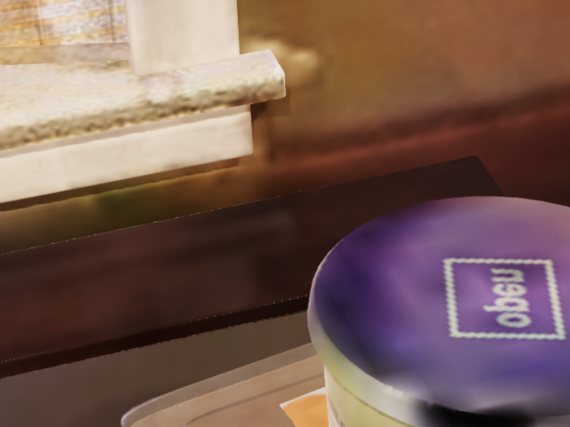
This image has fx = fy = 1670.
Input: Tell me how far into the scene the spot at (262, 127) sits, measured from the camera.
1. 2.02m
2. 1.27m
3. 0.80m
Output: 2
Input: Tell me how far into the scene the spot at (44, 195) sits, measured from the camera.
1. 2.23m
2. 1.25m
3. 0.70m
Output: 2
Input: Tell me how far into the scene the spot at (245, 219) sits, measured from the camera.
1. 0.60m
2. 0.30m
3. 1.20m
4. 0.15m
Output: 3
